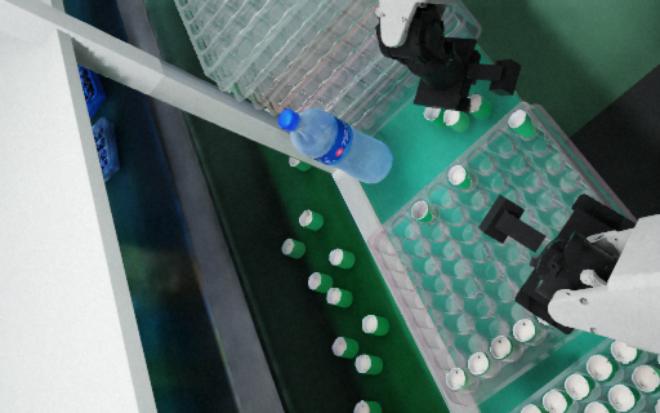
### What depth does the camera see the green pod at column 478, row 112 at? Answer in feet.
Around 3.5 feet.

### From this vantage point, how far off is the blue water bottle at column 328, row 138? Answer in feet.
Around 3.5 feet.

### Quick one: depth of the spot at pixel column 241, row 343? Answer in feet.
Around 4.3 feet.

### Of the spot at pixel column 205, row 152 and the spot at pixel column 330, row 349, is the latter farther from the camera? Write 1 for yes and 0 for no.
0

